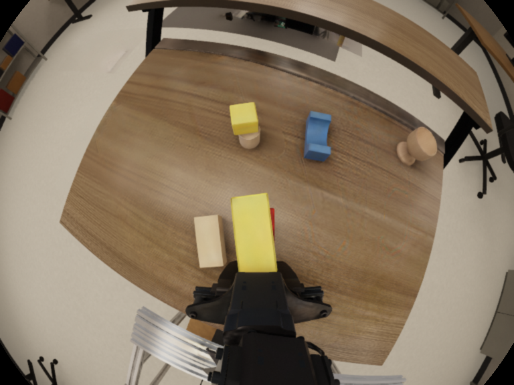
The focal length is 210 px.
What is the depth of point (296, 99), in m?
0.294
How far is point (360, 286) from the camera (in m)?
0.243
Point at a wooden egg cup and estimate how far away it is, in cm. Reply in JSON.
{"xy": [418, 145], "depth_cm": 22.1}
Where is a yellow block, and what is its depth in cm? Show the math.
Pixel: (245, 120)
Endpoints: (230, 120), (257, 116)
Span in the image = √((257 - 230)² + (120 - 116)²) = 27 px
Physical span ≈ 3.1 cm
Distance = focal length · physical span / span in the image = 210 · 3.1 / 27 = 24.1 cm
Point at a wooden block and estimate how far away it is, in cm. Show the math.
Pixel: (206, 235)
Endpoints: (207, 215), (213, 266)
Span in the image = √((213 - 207)² + (266 - 215)²) = 51 px
Physical span ≈ 5.9 cm
Distance = focal length · physical span / span in the image = 210 · 5.9 / 51 = 24.3 cm
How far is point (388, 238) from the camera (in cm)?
25.4
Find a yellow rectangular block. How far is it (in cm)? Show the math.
Pixel: (250, 254)
Endpoints: (234, 236), (273, 232)
Span in the image = √((273 - 234)² + (236 - 232)²) = 39 px
Physical span ≈ 2.9 cm
Distance = focal length · physical span / span in the image = 210 · 2.9 / 39 = 15.6 cm
